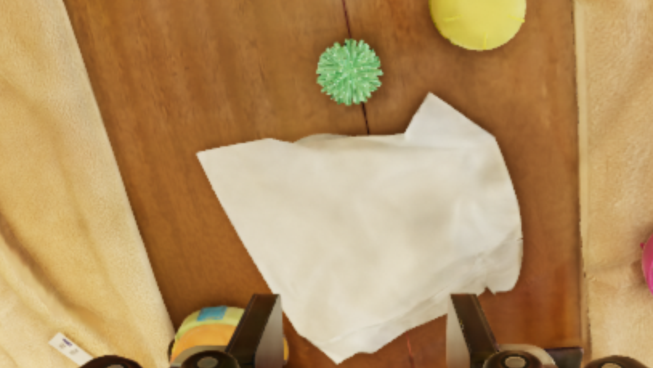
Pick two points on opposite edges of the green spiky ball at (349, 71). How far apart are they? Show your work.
True span: about 3.5 cm
Edges: (318, 77), (376, 67)
Span in the image = sqrt((376 - 318)^2 + (77 - 67)^2) = 59 px
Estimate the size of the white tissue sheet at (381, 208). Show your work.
True span: about 19.4 cm
Edges: (256, 265), (501, 154)
Span in the image = sqrt((501 - 256)^2 + (265 - 154)^2) = 269 px
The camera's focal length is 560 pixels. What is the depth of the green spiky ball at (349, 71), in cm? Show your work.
Distance = focal length * true span / span in the image = 560 * 3.5 / 59 = 33.2 cm
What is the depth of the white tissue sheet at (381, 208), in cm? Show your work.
Distance = focal length * true span / span in the image = 560 * 19.4 / 269 = 40.4 cm
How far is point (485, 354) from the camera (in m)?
0.11
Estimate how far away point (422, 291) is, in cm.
39.9
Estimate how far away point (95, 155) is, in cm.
37.3
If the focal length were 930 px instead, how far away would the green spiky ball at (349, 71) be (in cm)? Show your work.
Distance = focal length * true span / span in the image = 930 * 3.5 / 59 = 55.2 cm
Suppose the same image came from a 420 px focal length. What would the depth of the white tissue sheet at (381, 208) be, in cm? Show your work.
Distance = focal length * true span / span in the image = 420 * 19.4 / 269 = 30.3 cm
